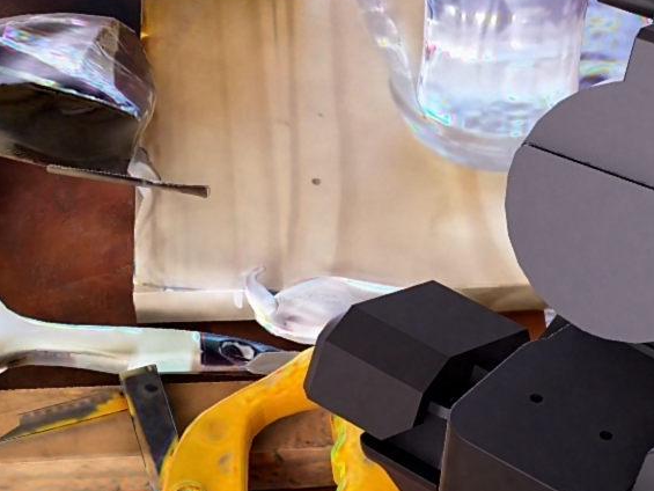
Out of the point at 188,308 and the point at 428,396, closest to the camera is the point at 428,396.
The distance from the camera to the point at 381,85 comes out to 1049 mm.
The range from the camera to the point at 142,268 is 960 mm.
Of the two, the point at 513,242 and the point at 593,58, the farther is the point at 593,58.
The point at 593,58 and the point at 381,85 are 1418 mm apart.
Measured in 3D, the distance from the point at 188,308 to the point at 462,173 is 141 mm.
